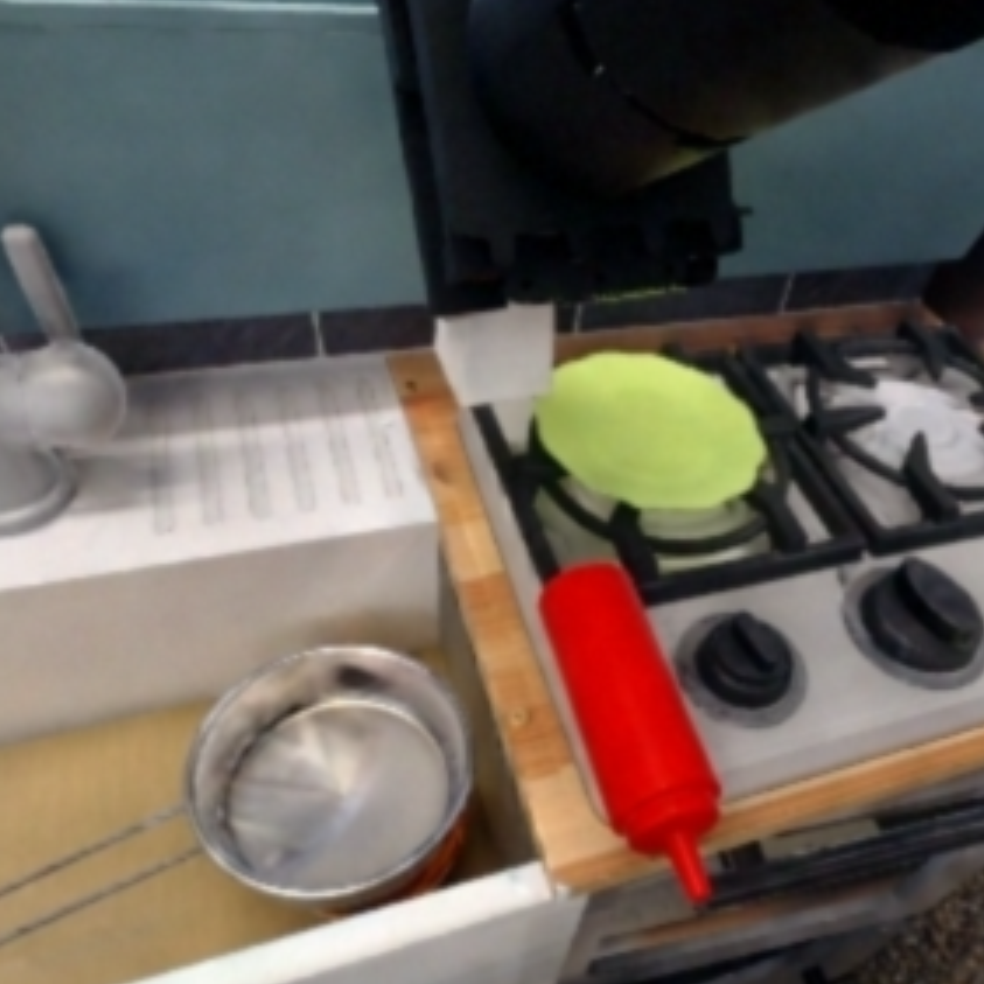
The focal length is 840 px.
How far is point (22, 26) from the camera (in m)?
0.236
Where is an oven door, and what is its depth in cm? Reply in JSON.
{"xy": [803, 968], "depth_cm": 62.4}
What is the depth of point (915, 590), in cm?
31.3
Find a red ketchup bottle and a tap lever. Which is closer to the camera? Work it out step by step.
Red ketchup bottle: at (646, 744), depth: about 24.1 cm
Tap lever: at (92, 390), depth: about 29.8 cm
Depths: 24.1 < 29.8
Closer to the camera: red ketchup bottle
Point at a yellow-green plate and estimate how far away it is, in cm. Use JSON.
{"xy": [618, 449], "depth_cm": 34.2}
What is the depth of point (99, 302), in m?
0.319
